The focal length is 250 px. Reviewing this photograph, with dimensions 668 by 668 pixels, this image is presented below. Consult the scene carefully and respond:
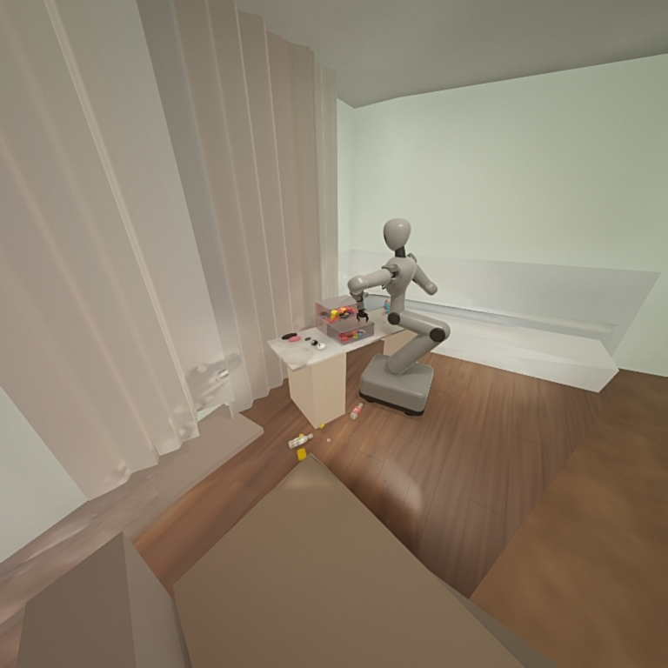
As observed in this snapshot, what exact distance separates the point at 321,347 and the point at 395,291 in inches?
27.19

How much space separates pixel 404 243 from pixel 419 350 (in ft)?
2.660

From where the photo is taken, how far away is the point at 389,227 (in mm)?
1733

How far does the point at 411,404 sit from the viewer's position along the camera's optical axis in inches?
81.30

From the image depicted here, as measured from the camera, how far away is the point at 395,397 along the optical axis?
6.920ft

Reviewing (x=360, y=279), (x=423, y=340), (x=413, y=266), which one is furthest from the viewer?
(x=423, y=340)

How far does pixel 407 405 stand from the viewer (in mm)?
2089

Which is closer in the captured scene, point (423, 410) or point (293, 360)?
point (293, 360)

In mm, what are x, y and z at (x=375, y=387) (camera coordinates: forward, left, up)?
(2165, -354, -458)

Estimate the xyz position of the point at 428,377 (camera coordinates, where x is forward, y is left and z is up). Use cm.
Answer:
(219.6, -82.0, -37.4)

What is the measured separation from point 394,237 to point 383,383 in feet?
3.774

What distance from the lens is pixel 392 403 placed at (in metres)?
2.149

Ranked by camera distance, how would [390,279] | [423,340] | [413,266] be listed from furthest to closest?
[423,340] → [413,266] → [390,279]

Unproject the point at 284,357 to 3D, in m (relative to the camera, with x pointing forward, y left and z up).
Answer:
(1.821, 0.354, -0.166)

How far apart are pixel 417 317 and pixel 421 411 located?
78.1 cm

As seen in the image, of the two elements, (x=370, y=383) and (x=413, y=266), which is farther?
(x=370, y=383)

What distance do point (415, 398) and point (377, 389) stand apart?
0.319 metres

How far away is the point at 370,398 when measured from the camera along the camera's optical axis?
2.234 metres

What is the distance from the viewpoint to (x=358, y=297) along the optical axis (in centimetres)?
186.1

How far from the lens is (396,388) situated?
2.080 metres

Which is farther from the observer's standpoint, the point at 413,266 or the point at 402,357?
the point at 402,357

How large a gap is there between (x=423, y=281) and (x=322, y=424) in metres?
1.439

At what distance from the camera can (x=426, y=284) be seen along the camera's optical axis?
2092mm
